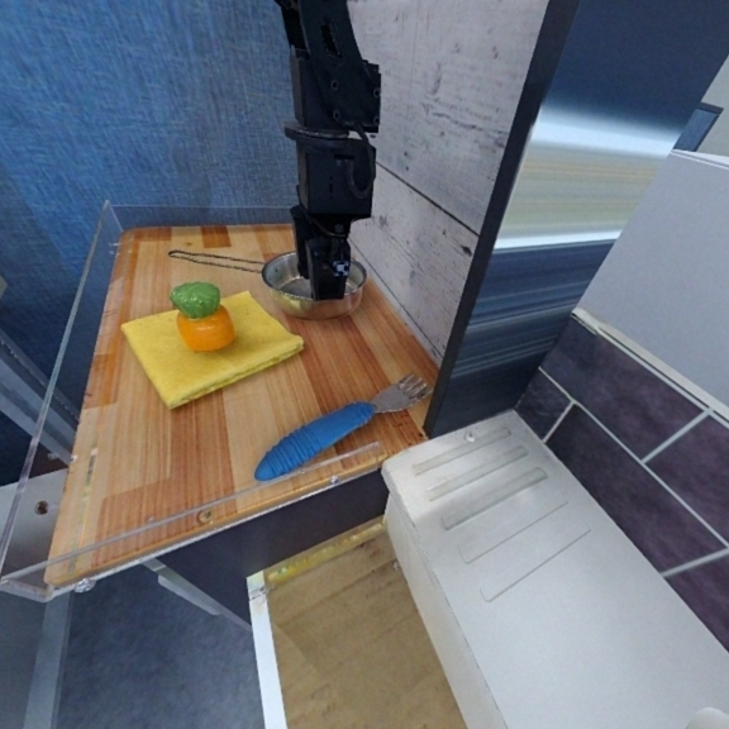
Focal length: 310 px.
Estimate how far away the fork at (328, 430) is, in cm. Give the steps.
Real size ~ 13.6 cm
Opposite edges: (254, 472), (419, 380)
Size in pixels = sqrt((419 - 254)**2 + (472 - 380)**2) = 189 px
Depth = focal length * real size / size in pixels = 310 * 13.6 / 189 = 22.3 cm
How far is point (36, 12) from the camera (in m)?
0.29
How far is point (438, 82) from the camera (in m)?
0.20
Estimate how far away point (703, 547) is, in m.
0.16
